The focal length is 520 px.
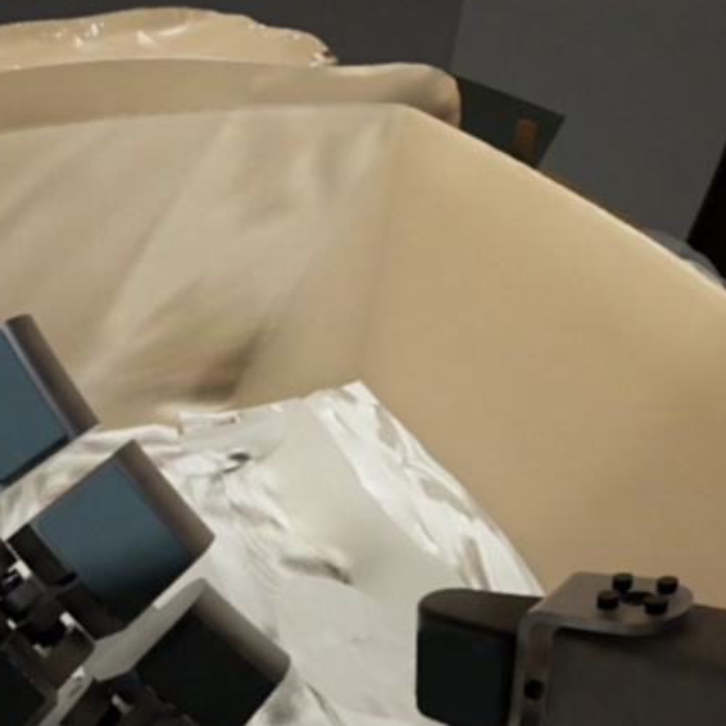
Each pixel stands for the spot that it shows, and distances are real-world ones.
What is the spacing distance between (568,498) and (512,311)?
4.4 cm

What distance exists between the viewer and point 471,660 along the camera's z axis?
78 mm

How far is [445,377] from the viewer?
0.441ft

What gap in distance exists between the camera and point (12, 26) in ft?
0.663

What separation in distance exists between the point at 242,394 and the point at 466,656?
99 mm

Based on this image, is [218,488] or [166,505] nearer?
[166,505]

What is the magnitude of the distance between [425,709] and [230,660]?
3.7 cm

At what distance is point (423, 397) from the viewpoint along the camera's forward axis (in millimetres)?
145

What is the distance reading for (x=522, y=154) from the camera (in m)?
0.842

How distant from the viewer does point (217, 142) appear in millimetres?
99

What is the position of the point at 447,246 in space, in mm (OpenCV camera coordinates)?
(20, -28, 121)

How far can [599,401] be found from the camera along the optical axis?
96 mm

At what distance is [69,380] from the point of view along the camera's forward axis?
82 millimetres

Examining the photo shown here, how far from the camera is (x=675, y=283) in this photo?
0.076m

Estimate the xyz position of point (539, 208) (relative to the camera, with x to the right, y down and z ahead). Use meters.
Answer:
(0.036, -0.030, 0.096)

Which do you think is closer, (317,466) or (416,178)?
(416,178)

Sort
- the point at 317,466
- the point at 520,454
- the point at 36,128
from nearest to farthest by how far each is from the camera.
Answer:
the point at 36,128 → the point at 520,454 → the point at 317,466

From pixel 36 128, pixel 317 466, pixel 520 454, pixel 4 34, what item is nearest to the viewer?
pixel 36 128

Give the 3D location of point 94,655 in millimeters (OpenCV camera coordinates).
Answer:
(-62, 72, 100)

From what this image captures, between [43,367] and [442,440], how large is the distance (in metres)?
0.103

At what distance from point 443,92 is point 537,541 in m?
0.118

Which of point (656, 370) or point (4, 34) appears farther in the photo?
point (4, 34)
